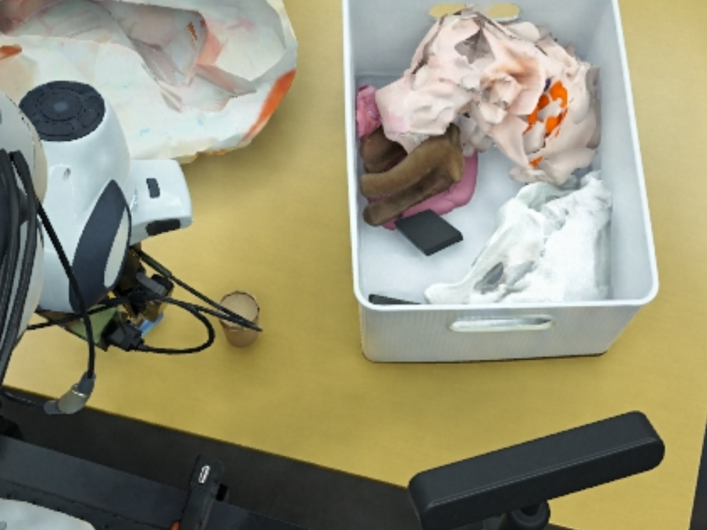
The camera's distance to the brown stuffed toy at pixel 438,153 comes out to 4.7 feet.
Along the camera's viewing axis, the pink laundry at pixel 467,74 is 4.7 feet out.
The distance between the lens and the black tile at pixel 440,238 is 4.8 feet.
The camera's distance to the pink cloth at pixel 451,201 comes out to 4.8 feet.
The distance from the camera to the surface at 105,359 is 4.6 feet.
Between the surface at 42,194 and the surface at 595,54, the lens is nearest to the surface at 42,194.
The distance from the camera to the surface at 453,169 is 4.7 feet.
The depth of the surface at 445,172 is 4.7 feet.
